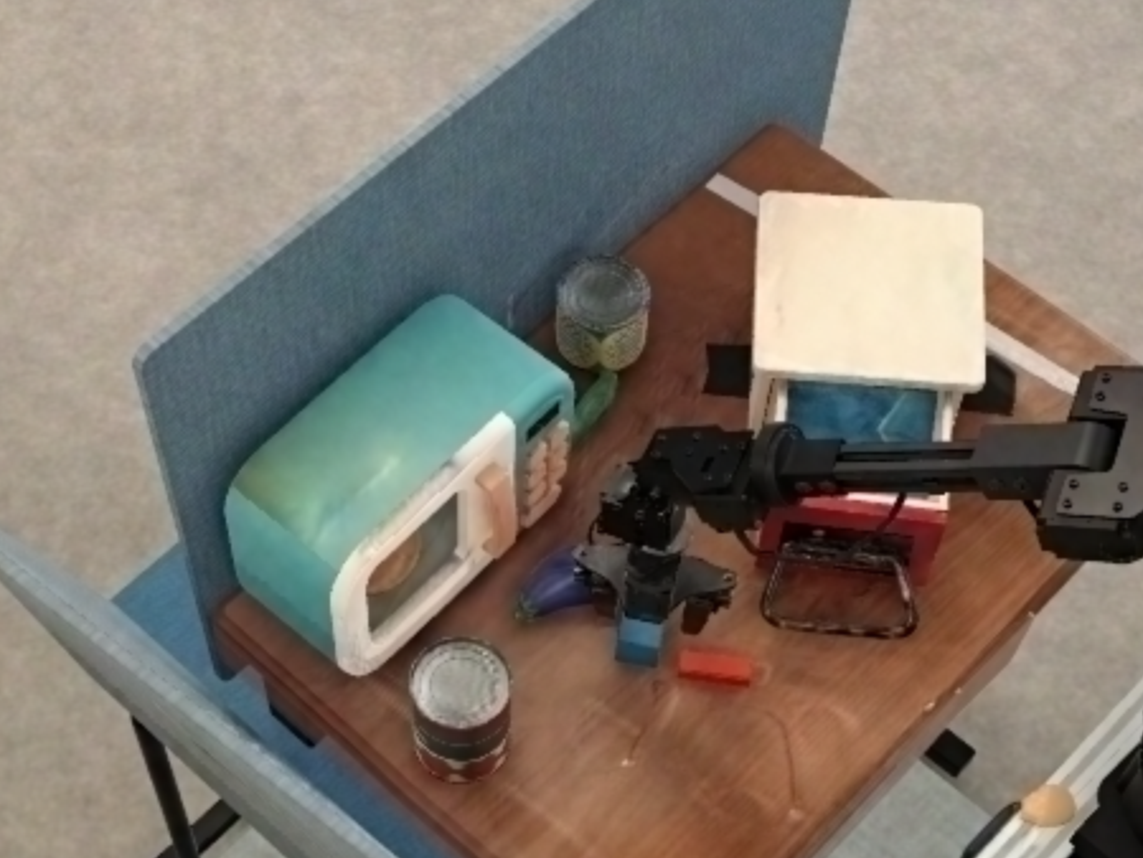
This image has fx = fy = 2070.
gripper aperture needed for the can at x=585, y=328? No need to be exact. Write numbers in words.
Six centimetres
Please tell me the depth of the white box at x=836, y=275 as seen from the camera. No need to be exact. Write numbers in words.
One hundred thirty-nine centimetres
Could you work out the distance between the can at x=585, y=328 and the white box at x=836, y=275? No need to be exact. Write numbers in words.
Eighteen centimetres
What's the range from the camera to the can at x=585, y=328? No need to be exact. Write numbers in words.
One hundred forty-four centimetres
